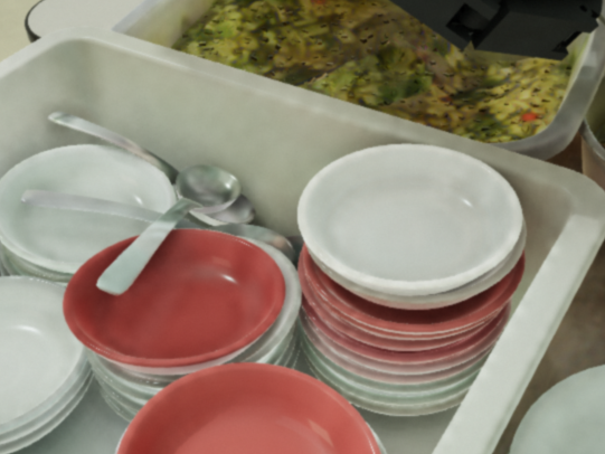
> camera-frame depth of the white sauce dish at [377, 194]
About 38.8 cm.
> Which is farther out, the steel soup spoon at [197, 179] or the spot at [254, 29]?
I'd go with the spot at [254, 29].
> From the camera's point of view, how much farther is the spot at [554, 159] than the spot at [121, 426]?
Looks like 14.0 cm.
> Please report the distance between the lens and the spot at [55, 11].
Approximately 137.5 cm.
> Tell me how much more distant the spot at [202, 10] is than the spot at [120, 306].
By about 22.0 cm.
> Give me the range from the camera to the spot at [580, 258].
33.1 cm.
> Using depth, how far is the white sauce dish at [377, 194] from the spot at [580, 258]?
It comes to 9.8 cm.
